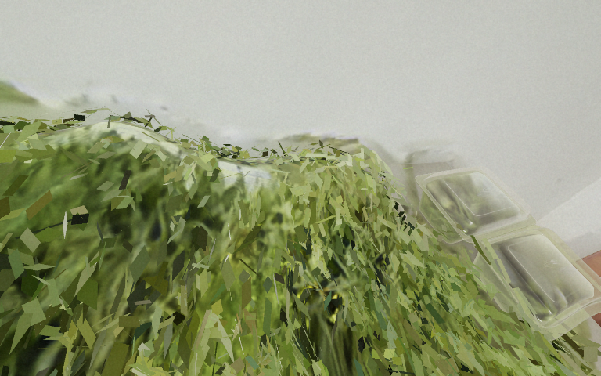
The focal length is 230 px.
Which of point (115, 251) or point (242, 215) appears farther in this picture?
point (242, 215)

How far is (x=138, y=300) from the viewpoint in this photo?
151mm

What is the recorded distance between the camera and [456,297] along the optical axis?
0.259m

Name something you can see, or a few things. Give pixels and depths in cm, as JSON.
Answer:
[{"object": "small clear container", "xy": [499, 215], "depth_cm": 29.9}]

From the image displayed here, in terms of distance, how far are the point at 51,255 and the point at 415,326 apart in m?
0.298

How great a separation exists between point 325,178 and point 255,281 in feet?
0.430

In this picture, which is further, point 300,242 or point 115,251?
point 300,242

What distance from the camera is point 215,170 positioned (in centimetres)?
23.4

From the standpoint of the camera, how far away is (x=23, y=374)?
11.5cm

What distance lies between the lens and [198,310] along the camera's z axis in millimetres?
167

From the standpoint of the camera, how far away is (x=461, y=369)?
0.220 m

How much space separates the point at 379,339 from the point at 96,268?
24.6 cm

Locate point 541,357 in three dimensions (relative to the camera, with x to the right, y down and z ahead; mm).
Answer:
(225, 158, 210)

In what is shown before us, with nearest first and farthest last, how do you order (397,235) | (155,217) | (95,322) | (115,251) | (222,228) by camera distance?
1. (95,322)
2. (115,251)
3. (155,217)
4. (222,228)
5. (397,235)

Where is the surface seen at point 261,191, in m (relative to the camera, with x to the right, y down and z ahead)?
(-0.042, 0.004, 0.242)

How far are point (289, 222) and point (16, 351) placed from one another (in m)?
0.183

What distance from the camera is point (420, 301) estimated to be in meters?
0.267

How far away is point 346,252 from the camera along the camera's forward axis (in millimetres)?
242
